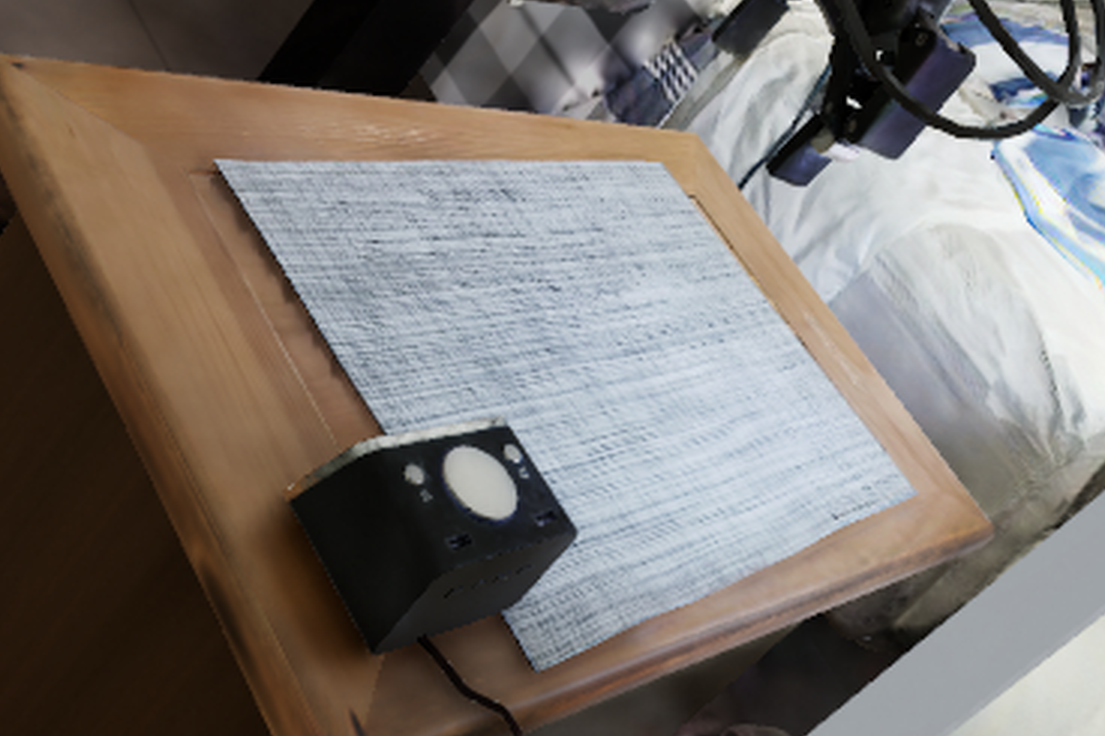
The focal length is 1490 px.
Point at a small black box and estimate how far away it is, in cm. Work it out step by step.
Location: (478, 524)
Endpoints: (330, 581), (537, 468)
Apparent size = √((537 - 330)² + (581 - 468)²) = 236 px
Actual size ≈ 10.7 cm
Distance from the camera = focal length · actual size / apparent size = 1490 · 10.7 / 236 = 67.6 cm
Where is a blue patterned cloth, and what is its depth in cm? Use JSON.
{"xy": [1094, 217], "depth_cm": 176.0}
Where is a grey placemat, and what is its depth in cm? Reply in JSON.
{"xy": [710, 431], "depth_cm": 95.8}
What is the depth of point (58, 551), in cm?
78.8
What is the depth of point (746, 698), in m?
1.84
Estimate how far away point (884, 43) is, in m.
0.65
